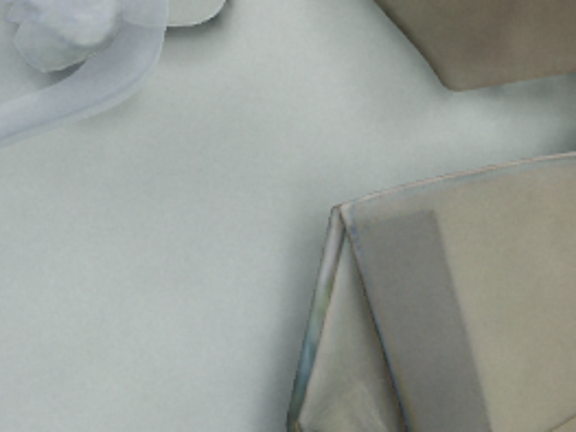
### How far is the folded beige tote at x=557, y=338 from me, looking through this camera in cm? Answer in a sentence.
The picture puts the folded beige tote at x=557, y=338 at a depth of 30.7cm.

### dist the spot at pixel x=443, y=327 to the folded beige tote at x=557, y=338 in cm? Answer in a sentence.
The 3D distance between the spot at pixel x=443, y=327 and the folded beige tote at x=557, y=338 comes to 9.1cm.

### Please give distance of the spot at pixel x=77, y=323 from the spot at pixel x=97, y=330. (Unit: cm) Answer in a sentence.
The 3D distance between the spot at pixel x=77, y=323 and the spot at pixel x=97, y=330 comes to 1.0cm.

